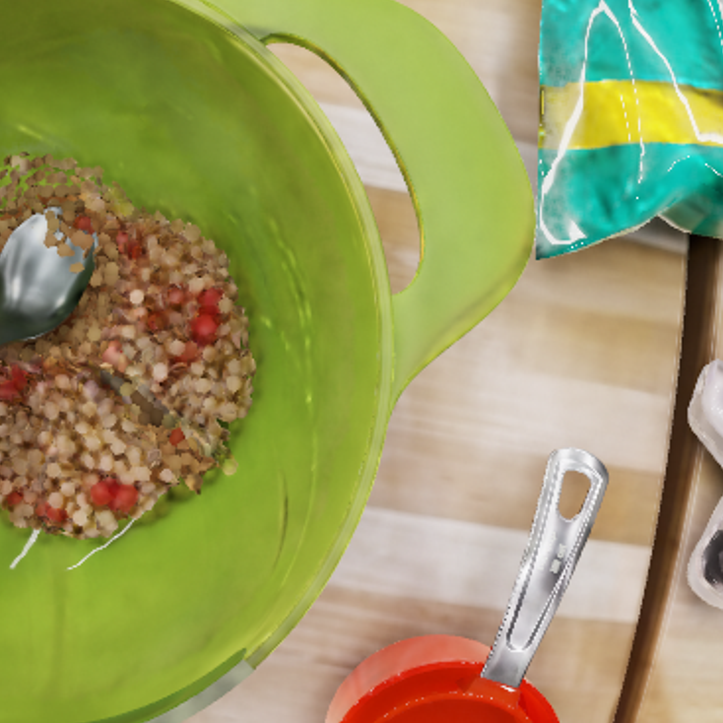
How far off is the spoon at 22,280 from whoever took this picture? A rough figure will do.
The spoon at 22,280 sits about 0.21 metres away.
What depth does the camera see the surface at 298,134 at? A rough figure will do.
Its depth is about 0.17 metres.
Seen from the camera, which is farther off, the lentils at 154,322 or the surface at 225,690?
It's the lentils at 154,322.
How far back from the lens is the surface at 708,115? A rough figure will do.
It's roughly 0.20 metres from the lens.
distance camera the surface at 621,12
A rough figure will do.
I'd estimate 0.21 metres.
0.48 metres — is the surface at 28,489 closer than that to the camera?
yep
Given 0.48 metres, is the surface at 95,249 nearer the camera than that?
yep
